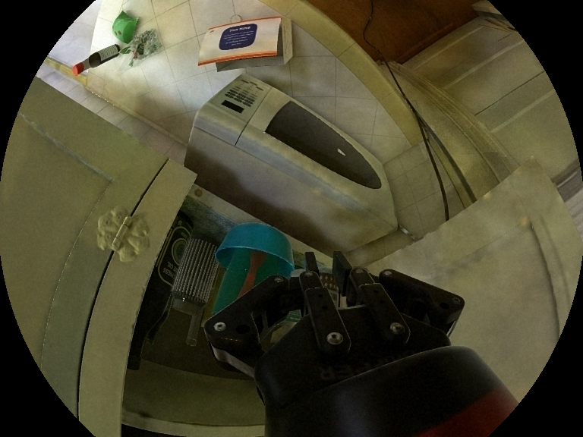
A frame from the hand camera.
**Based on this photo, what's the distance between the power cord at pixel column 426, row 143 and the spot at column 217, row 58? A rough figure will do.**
about 45 centimetres

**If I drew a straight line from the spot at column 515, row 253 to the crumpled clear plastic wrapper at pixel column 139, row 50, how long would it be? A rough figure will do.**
about 84 centimetres

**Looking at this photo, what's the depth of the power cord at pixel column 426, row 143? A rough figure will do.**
about 36 centimetres

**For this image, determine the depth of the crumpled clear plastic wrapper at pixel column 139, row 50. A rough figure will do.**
about 29 centimetres

